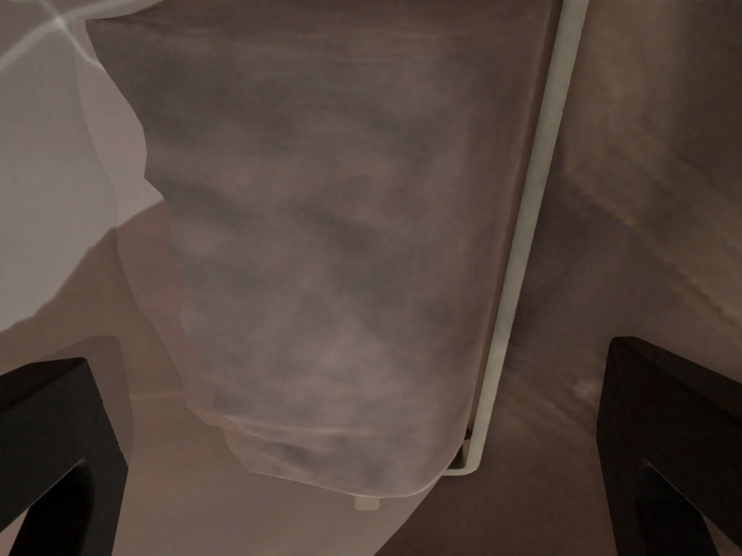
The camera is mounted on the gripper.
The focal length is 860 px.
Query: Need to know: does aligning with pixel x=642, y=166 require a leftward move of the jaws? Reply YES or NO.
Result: NO.
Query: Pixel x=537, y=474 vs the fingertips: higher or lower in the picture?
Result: Pixel x=537, y=474 is lower in the picture.
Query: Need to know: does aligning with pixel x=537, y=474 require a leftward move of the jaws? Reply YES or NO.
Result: NO.
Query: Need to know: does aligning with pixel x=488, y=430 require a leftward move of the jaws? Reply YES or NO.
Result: NO.
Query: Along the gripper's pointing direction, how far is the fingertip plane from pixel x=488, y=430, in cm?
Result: Looks like 2.3cm.
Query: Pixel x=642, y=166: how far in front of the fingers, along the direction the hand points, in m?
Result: 0.009m ahead.
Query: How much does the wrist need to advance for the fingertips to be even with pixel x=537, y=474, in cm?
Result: Close to 2.1cm.
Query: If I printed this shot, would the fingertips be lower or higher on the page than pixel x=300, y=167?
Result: The fingertips are lower in the shot.
